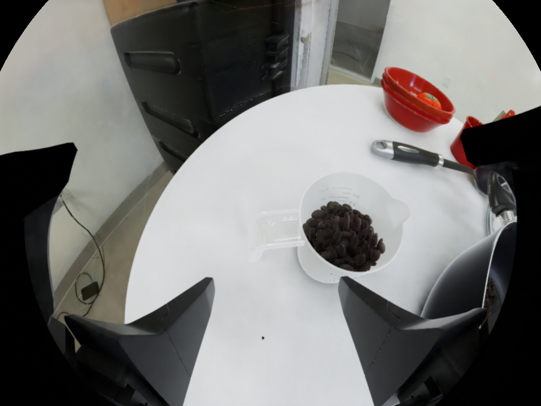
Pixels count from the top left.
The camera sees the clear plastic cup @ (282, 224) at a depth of 147 mm.
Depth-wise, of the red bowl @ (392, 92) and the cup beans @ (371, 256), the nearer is the cup beans.
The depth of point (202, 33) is 276 mm.
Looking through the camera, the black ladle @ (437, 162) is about 249 mm away.
